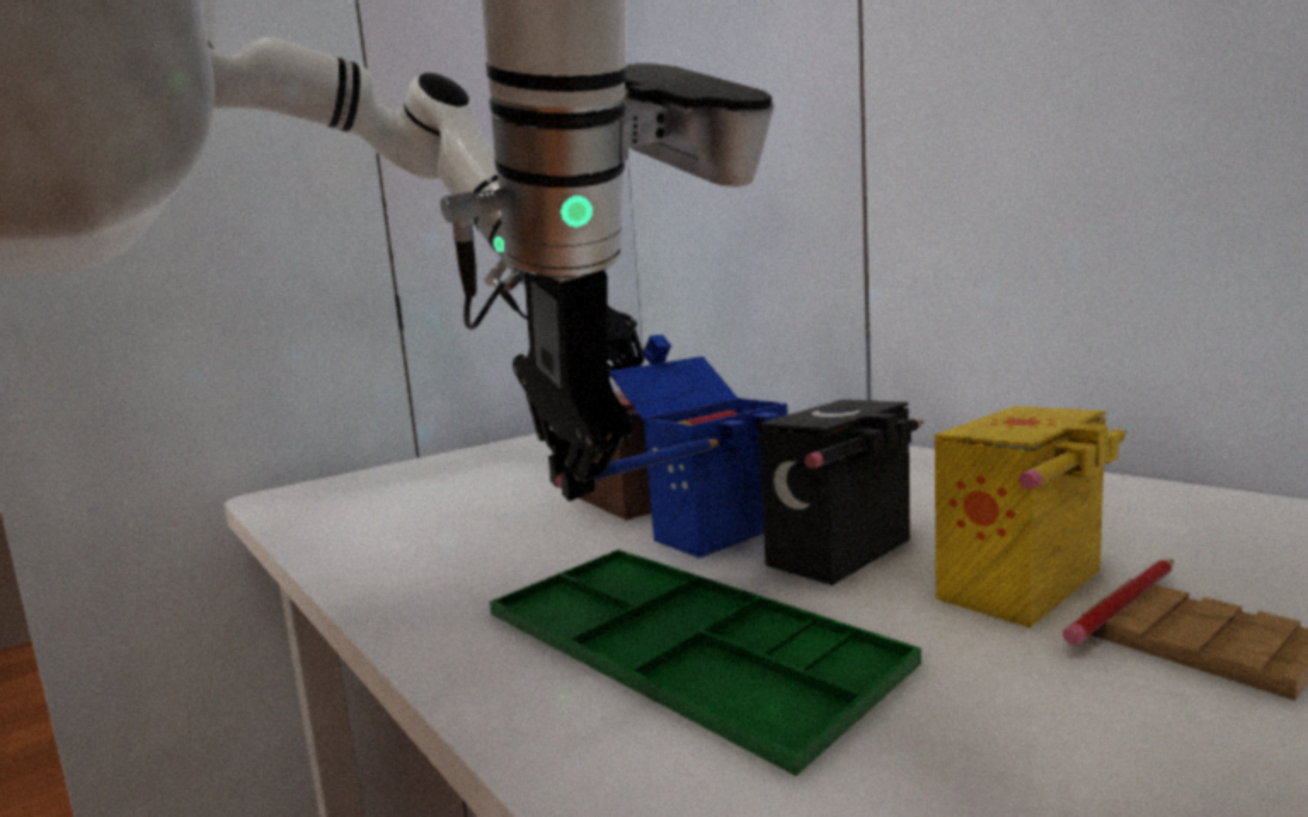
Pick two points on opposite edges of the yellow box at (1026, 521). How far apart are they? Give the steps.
Real size ≈ 13.3 cm
Opposite edges: (1026, 407), (1026, 625)
Size in pixels = 625 − 407 = 218 px
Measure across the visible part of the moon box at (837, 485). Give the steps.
Real size ≈ 12.6 cm
Opposite edges: (833, 401), (842, 580)
Size in pixels = √((842 − 833)² + (580 − 401)²) = 179 px
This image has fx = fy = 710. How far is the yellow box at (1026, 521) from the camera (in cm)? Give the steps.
Depth = focal length × real size / size in pixels = 710 × 13.3 / 218 = 43.3 cm
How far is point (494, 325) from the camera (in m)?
0.975
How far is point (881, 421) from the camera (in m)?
0.454
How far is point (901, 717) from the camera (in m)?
0.315
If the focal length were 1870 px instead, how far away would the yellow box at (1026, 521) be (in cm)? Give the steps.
Depth = focal length × real size / size in pixels = 1870 × 13.3 / 218 = 114.1 cm
